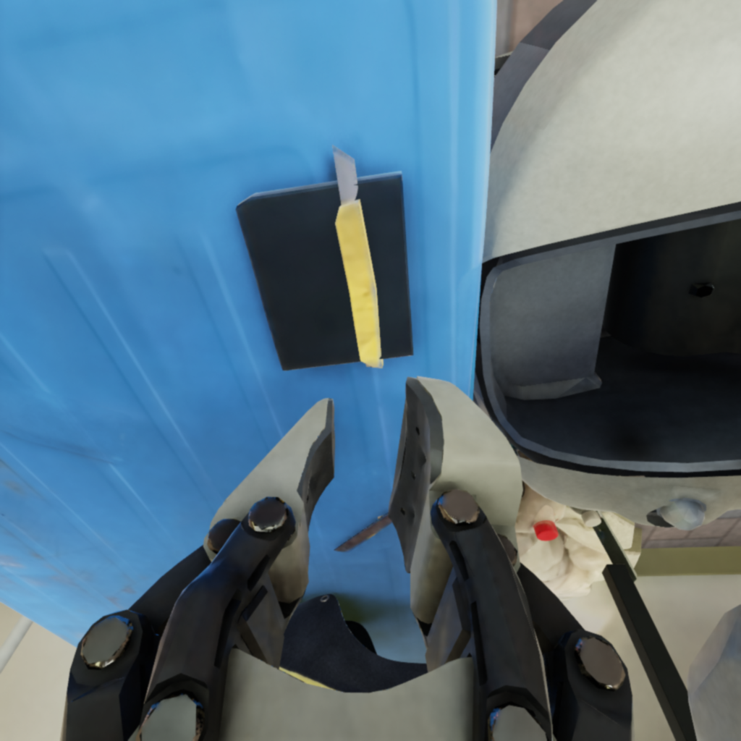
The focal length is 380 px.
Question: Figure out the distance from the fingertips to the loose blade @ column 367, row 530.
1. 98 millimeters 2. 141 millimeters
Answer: 2.

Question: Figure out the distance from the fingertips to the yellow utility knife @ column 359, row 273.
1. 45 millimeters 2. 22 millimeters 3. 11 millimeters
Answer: 1.

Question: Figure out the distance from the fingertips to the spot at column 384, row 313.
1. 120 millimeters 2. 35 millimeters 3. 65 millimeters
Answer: 2.

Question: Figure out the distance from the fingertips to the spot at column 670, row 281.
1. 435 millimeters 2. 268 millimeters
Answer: 1.

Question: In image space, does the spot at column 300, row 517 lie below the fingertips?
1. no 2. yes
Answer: 2.

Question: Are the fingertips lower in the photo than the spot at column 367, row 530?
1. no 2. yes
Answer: 1.

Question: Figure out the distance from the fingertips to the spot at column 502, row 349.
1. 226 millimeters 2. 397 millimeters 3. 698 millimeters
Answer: 2.

